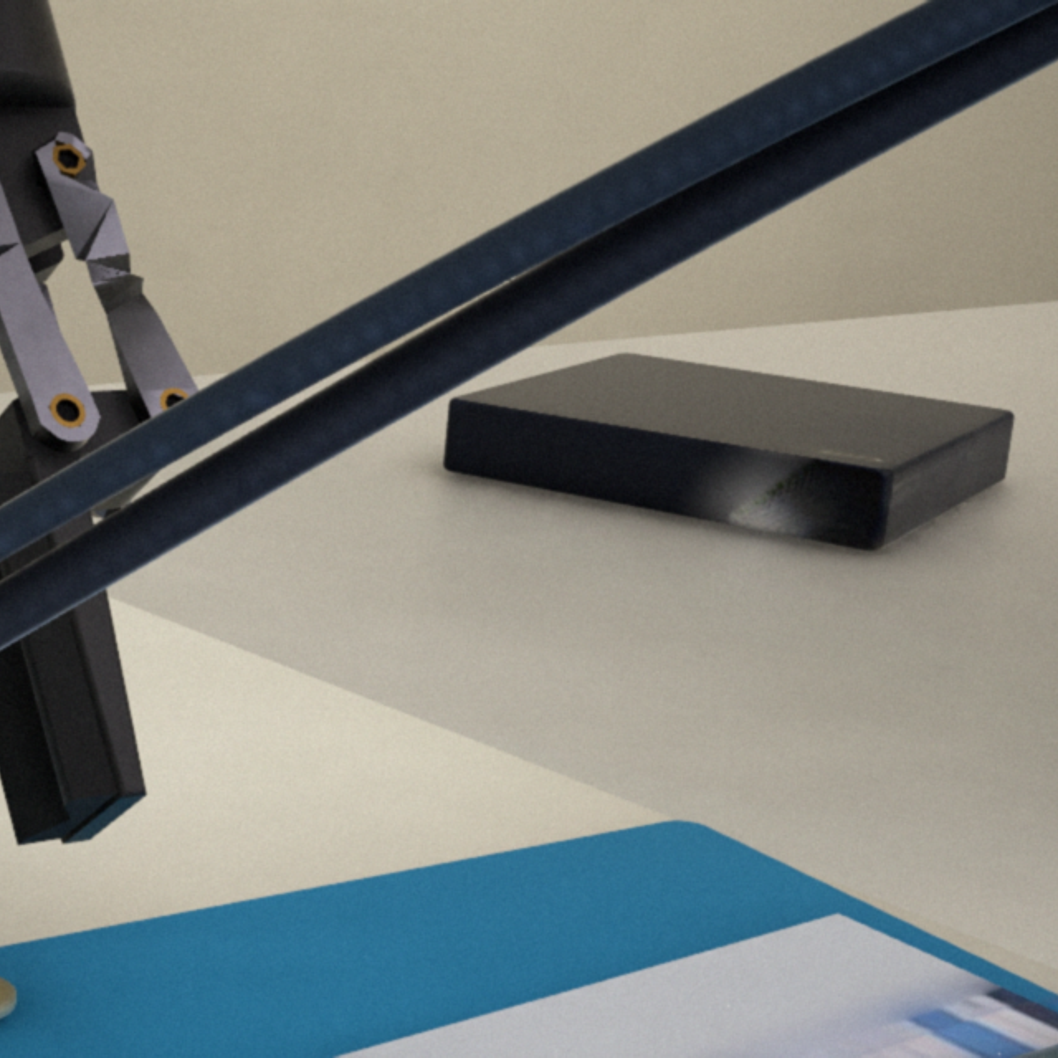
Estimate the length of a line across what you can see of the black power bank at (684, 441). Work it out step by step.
Physical size ≈ 18.2 cm
Opposite edges: (448, 406), (988, 488)
Size in pixels = √((988 − 448)² + (488 − 406)²) = 546 px
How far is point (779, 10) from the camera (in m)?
1.76
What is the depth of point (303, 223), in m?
1.50
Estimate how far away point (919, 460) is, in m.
0.74
